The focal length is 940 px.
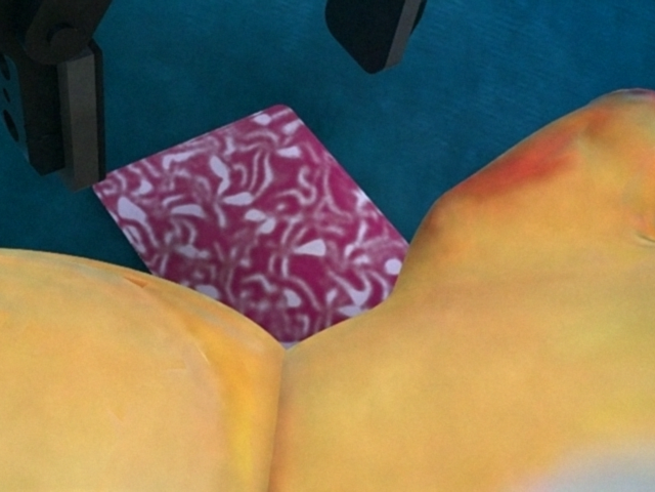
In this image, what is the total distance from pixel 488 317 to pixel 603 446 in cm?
2.2

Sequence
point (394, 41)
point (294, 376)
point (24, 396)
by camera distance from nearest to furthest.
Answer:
point (24, 396) < point (294, 376) < point (394, 41)

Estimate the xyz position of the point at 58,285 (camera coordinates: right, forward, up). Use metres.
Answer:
(-0.029, 0.101, -0.004)

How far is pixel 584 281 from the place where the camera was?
0.372 feet

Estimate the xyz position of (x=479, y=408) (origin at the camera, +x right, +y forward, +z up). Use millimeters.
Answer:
(15, 93, -16)

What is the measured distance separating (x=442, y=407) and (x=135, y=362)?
0.031 meters

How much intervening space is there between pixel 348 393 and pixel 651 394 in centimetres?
3.1

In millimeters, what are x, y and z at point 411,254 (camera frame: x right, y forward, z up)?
(12, 135, -1)

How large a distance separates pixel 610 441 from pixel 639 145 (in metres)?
0.064

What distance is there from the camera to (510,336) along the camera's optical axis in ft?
0.333

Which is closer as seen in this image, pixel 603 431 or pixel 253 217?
pixel 603 431

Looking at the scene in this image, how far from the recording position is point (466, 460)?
8.9 cm

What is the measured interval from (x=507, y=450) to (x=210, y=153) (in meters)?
0.158

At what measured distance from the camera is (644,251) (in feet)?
0.409

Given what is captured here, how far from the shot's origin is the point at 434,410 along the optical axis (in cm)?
9.5

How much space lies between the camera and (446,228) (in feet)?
0.431

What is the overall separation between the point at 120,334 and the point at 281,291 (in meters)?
0.116

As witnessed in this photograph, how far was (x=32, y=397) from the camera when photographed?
0.284 ft

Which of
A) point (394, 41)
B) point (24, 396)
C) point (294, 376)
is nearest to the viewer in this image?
point (24, 396)

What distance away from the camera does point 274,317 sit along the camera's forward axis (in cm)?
20.9

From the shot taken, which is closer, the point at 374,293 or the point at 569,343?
the point at 569,343

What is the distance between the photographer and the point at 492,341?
101 millimetres
